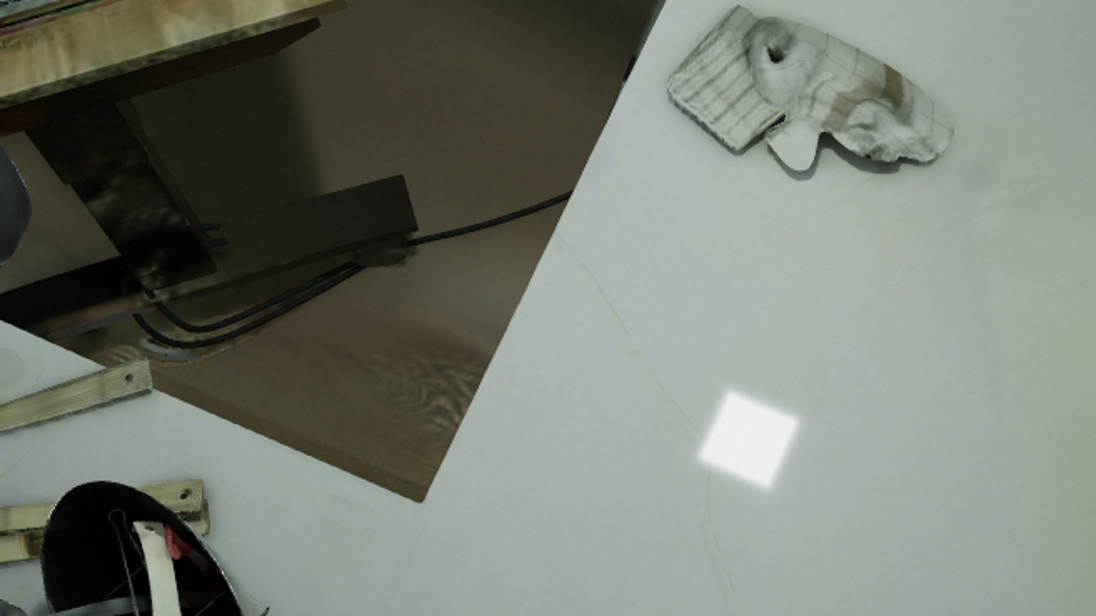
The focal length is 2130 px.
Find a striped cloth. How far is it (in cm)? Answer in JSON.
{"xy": [723, 79], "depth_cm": 176.4}
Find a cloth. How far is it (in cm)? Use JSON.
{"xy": [921, 131], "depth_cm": 172.7}
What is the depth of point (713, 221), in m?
1.74
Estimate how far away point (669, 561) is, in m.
1.64
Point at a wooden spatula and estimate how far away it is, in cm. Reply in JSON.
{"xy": [80, 388], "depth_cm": 174.9}
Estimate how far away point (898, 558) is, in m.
1.61
